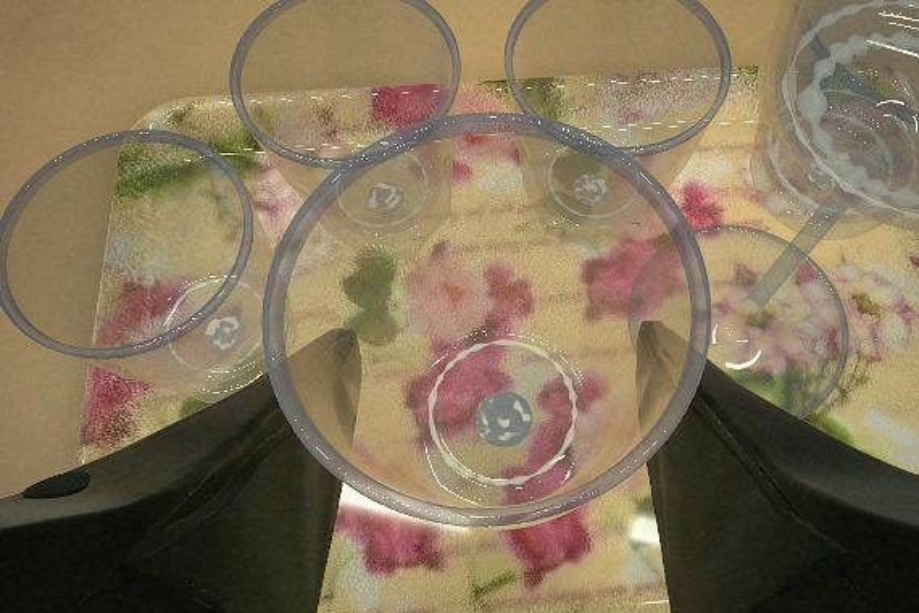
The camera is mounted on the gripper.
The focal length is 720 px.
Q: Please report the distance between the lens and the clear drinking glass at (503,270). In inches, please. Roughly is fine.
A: 6 in
